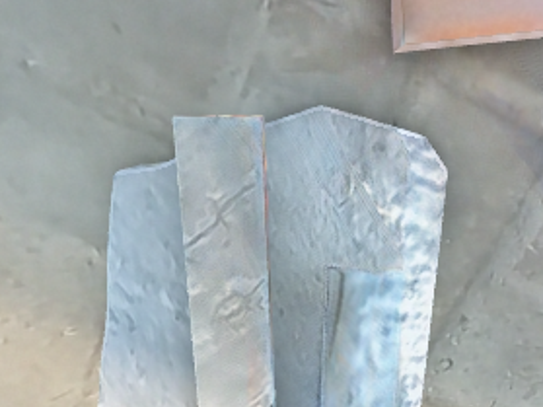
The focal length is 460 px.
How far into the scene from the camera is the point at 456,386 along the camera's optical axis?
323mm

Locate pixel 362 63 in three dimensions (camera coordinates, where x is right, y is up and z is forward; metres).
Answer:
(0.058, 0.083, 0.285)

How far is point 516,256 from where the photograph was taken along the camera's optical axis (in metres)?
0.297

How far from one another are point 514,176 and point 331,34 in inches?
5.78

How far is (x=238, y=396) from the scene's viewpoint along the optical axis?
0.239m

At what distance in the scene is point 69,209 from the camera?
326mm

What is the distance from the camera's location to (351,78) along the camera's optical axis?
0.288 m

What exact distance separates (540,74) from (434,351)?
198 mm

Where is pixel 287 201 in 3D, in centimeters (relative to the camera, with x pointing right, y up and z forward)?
(1.2, -0.1, 27.4)

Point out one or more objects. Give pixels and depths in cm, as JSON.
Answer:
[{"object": "long beige strip", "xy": [240, 221], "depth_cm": 22.1}]

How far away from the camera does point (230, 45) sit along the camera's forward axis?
0.962ft

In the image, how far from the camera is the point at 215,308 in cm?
23.1

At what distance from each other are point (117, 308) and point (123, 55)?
0.152 metres

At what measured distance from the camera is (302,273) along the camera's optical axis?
273 mm
